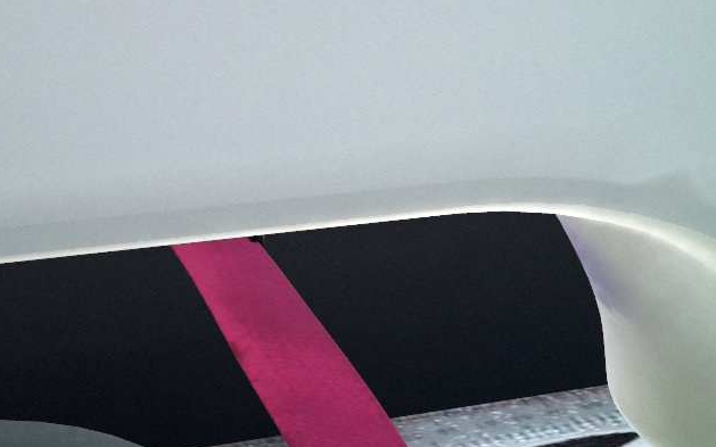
**Estimate, in the real 3D scene, the distance from the surface at (33, 143) to the surface at (373, 380). No need to be exact.**
2.2 metres.

**quick q: the surface at (373, 380) under 3 metres from the cam?**
Yes.

**distance camera the magenta fabric strips at (250, 292)
No need to be exact.**
0.6 metres.

**How far off is the surface at (442, 397) from whoever took this picture? No need to be exact.**
2.4 metres.

**Is the distance from the camera to the surface at (463, 387) greater than the distance to the surface at (33, 143)?**
Yes.

**What's the distance between the magenta fabric strips at (250, 292) and the surface at (319, 199)? No need to be exact.**
0.3 metres.

**Please tell me the depth of the surface at (511, 363) as seen from the camera. No need to be exact.**
2.5 metres.

